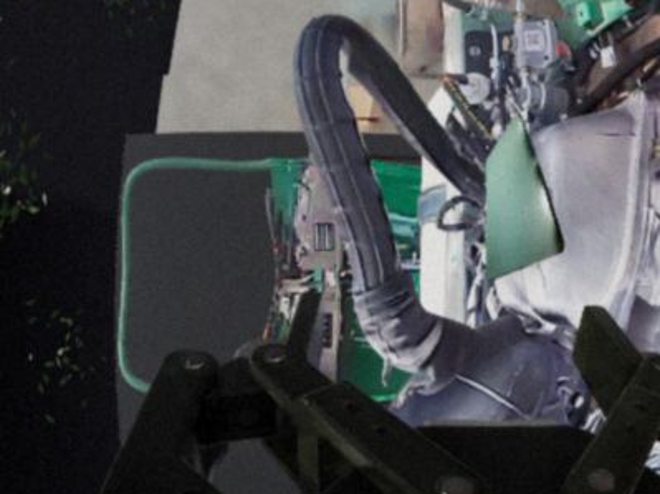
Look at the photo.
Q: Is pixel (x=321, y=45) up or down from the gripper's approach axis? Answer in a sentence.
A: In the gripper's own frame, the vertical direction toward pixel (x=321, y=45) is up.
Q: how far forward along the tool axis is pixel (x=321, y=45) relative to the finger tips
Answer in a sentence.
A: Along the gripper's pointing direction, pixel (x=321, y=45) lies ahead of the fingertips by 8.8 inches.
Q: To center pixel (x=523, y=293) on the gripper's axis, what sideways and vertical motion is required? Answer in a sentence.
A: In the end effector's frame, pointing the fingers straight at pixel (x=523, y=293) calls for a shift of 3.1 inches right and 2.7 inches down.
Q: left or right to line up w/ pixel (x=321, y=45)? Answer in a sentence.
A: Relative to the gripper, pixel (x=321, y=45) is on the left.
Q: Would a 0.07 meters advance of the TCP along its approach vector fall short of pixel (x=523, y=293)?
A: yes
